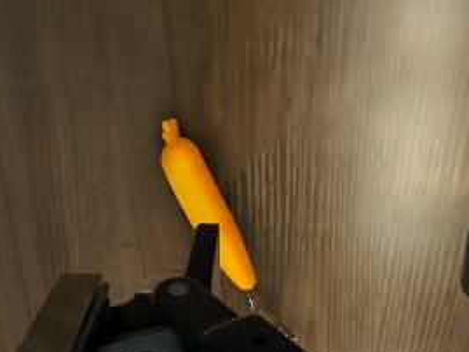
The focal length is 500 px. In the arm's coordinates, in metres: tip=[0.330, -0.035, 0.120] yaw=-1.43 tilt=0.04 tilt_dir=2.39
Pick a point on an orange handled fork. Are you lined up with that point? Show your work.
Orange handled fork: pixel (194, 189)
Spot straight below the gripper: (308, 154)
Error right in the image: about -0.056 m
Error up in the image: about -0.012 m
Image right, in the arm's axes = (cos(yaw), sin(yaw)) = (cos(-1.43), sin(-1.43)) = (0.140, -0.990)
Image up, in the arm's axes = (-sin(yaw), cos(yaw)) = (0.990, 0.140)
Move = error right * image right + error up * image up = -0.056 * (0.140, -0.990) + (-0.012) * (0.990, 0.140) = (-0.020, 0.054) m
New position = tip + move = (0.330, -0.035) + (-0.020, 0.054) = (0.310, 0.019) m
Length of the move = sqrt((-0.020)^2 + 0.054^2) = 0.058 m
Lined up (within 0.02 m)? 0.058 >= 0.02, so no
